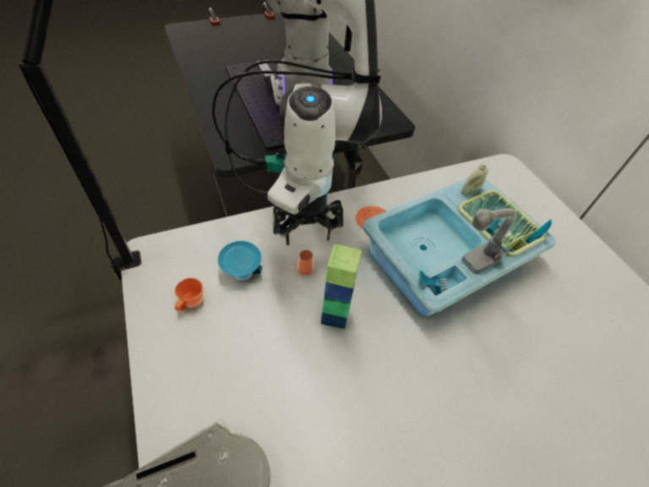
[INFO] more remote of the green block at 337,266 and the light blue toy sink at 426,215: light blue toy sink
[INFO] camera range to the orange cup at 308,260 (cm): 90.6
[INFO] the blue round dish at 241,257 vs the spot at pixel 52,153 nearer: blue round dish at 241,257
[INFO] measured depth of the yellow green dish rack at 516,245 (cm): 94.0
[INFO] farther from camera (the spot at pixel 480,149 vs the grey toy faucet at 482,254): spot at pixel 480,149
[INFO] depth reading for the spot at pixel 247,145 (cm): 105.9
[INFO] depth of the spot at pixel 335,419 (cm): 74.1
